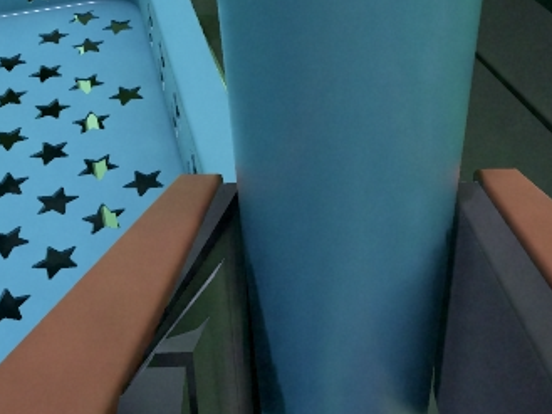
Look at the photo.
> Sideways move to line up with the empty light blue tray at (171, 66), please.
I'd say 4.4 cm left.
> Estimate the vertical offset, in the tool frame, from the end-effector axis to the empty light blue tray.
Estimate: 0.6 cm up.
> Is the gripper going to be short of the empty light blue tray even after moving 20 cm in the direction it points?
No.
